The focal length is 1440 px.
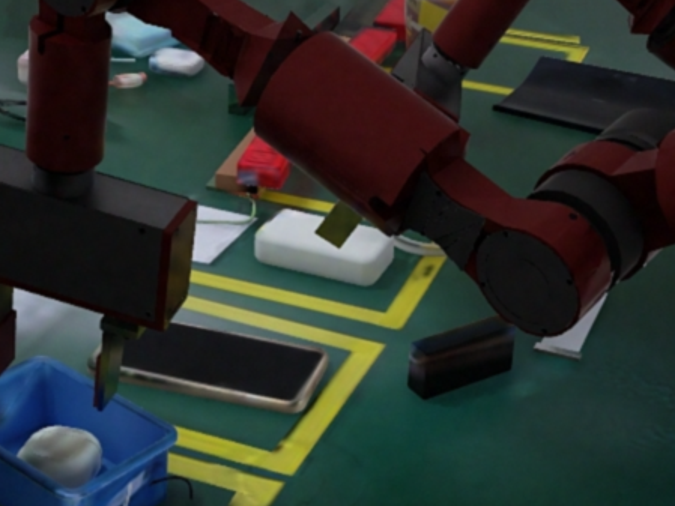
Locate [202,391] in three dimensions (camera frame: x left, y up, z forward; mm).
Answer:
(103, -106, 1108)

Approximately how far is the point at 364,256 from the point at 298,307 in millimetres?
75

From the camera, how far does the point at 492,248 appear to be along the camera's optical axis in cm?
73.6

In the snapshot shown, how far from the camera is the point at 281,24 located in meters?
0.789

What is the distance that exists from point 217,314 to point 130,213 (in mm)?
367

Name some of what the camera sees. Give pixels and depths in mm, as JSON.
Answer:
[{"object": "beige cased phone", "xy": [161, 368], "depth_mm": 1127}]

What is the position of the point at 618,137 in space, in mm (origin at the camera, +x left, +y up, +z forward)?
(-153, 63, 780)

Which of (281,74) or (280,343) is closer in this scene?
(281,74)

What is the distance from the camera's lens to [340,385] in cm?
113.5

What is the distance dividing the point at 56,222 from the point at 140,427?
18.9cm

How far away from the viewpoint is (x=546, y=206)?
2.398ft

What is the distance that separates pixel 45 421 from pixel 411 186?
17.52 inches

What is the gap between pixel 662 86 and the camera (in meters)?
1.694

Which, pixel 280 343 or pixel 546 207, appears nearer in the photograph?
pixel 546 207

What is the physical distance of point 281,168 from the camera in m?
1.383

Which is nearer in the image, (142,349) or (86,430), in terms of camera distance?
(86,430)

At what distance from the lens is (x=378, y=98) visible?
74.7cm

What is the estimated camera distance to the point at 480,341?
1.123 metres
